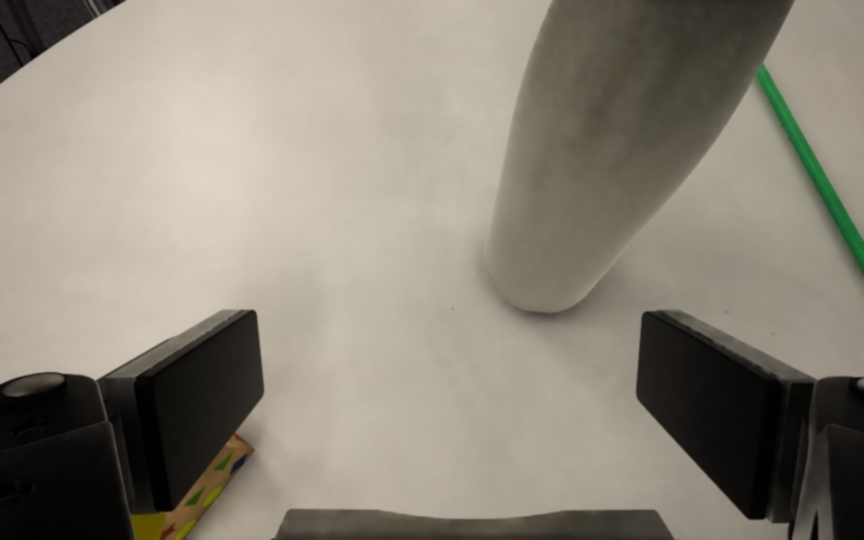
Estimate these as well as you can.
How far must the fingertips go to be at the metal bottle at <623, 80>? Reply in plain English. 0.08m away.
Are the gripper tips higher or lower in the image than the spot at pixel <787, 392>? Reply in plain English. The gripper tips are higher in the image.
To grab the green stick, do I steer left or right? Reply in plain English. I'd say right.
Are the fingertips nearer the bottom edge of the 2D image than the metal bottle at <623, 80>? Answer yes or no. Yes.
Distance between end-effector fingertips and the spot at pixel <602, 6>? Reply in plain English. It's 0.09m.
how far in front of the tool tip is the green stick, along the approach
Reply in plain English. Around 0.20m to go.
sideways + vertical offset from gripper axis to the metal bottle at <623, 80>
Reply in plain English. It's 0.05m to the right and 0.06m up in the gripper's frame.
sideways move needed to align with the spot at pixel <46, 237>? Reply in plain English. About 0.26m to the left.
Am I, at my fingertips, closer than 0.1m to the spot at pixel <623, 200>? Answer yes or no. yes
